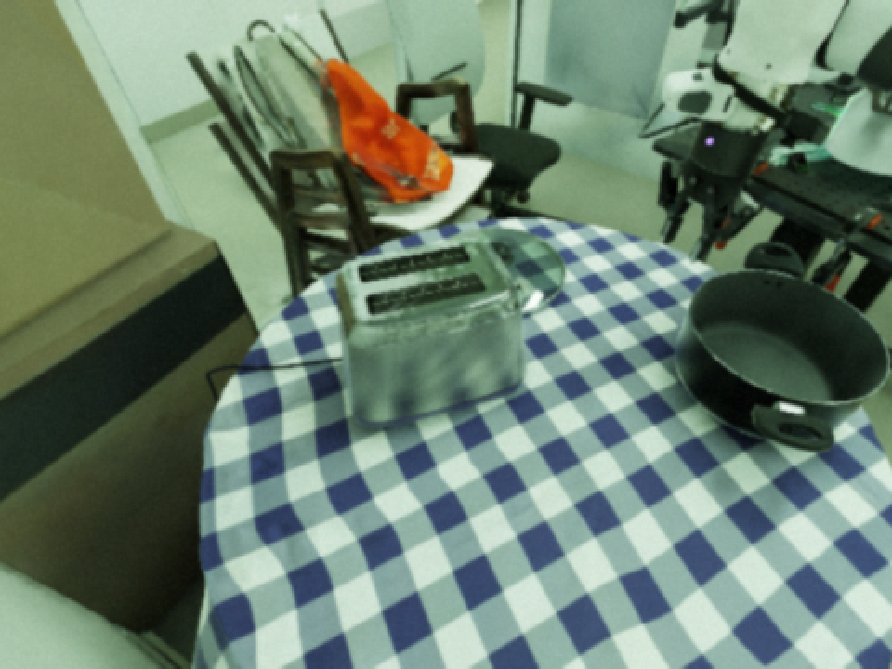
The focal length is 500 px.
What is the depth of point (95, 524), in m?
0.913
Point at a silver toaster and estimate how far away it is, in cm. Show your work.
Location: (445, 318)
Endpoints: (342, 348), (522, 312)
Size in the image = sqrt((522 - 342)**2 + (348 - 312)**2) = 184 px
True size ~ 21.2 cm
Depth = focal length * true size / size in the image = 500 * 21.2 / 184 = 57.6 cm
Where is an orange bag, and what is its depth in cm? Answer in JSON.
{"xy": [409, 164], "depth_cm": 143.3}
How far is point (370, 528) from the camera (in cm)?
56.7
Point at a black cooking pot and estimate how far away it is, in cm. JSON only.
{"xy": [775, 383], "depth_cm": 72.2}
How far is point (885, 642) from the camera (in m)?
0.498
